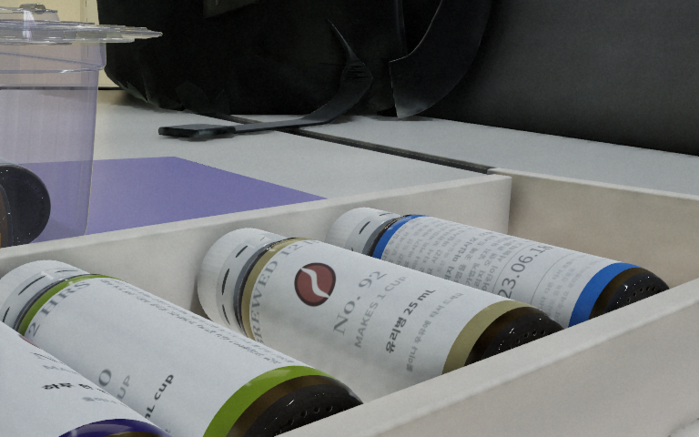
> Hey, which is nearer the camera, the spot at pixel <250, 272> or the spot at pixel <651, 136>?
spot at pixel <250, 272>
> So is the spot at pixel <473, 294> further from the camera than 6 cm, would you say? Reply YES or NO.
YES.
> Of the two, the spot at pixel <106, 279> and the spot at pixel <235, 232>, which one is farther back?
spot at pixel <235, 232>
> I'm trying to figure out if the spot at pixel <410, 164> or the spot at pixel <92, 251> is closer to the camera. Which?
spot at pixel <92, 251>
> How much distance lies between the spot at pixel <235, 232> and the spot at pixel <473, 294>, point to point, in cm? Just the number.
6.4
